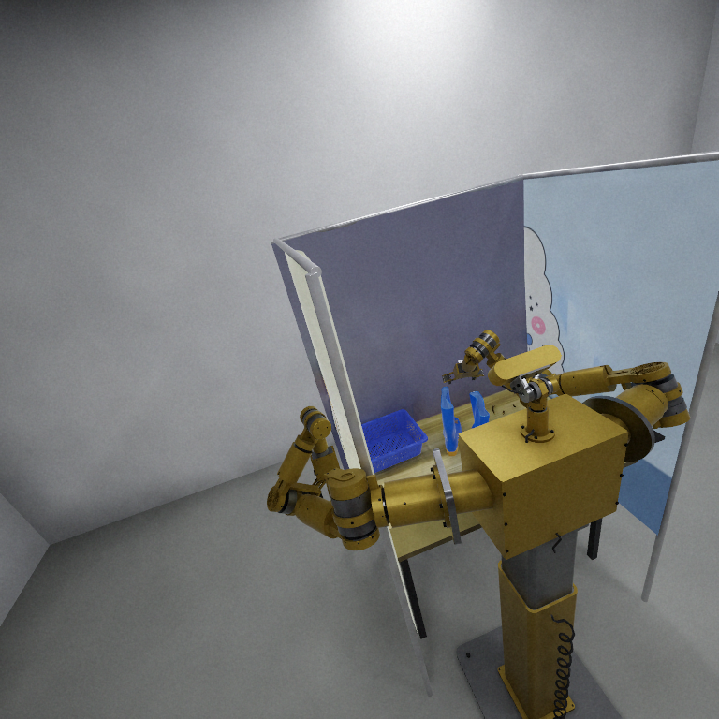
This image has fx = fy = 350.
> I need the actual distance from the blue rubber boot @ [447, 414] to the surface at [528, 532], not the on-screen one. Round it. Answer in a sentence.
The surface at [528, 532] lies at a distance from the blue rubber boot @ [447, 414] of about 2 feet.
> Estimate depth: the blue plastic mesh basket @ [388, 457]. Round it. Answer in a sentence.
The z-distance from the camera to the blue plastic mesh basket @ [388, 457] is 5 feet.
> Guess how far the blue rubber boot @ [447, 414] is from the lens. Round it. Answer in a sentence.
The z-distance from the camera to the blue rubber boot @ [447, 414] is 5 feet.
